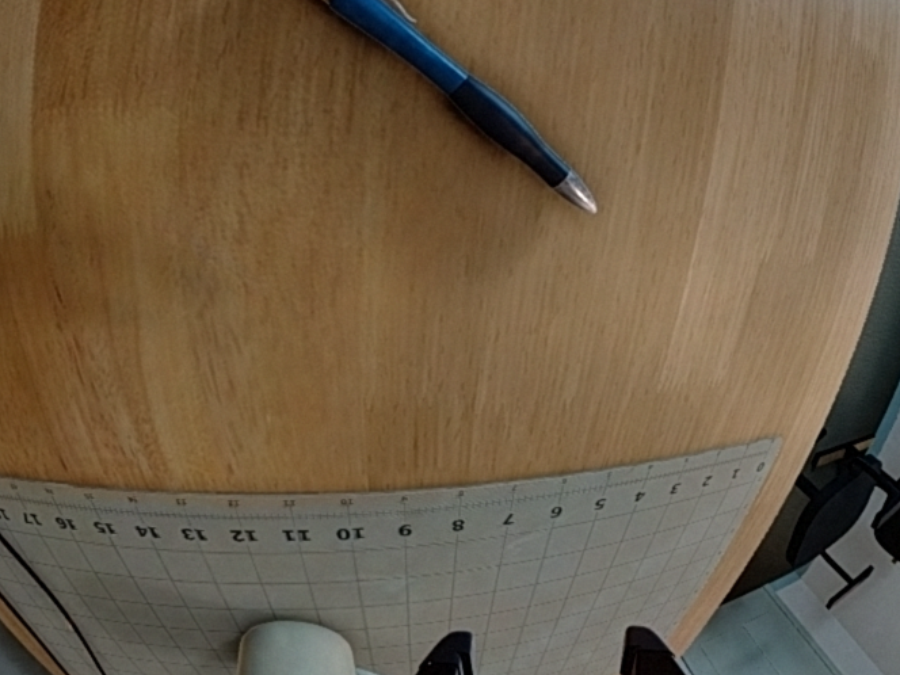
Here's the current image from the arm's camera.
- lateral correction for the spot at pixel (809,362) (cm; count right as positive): 18.0
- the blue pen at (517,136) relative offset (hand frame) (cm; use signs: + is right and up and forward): (-0.3, 11.5, 7.6)
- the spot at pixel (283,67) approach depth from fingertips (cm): 6.2
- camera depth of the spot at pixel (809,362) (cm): 25.3
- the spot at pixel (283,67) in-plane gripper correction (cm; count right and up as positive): (-7.3, 14.0)
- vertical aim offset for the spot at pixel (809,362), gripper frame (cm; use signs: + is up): 1.0
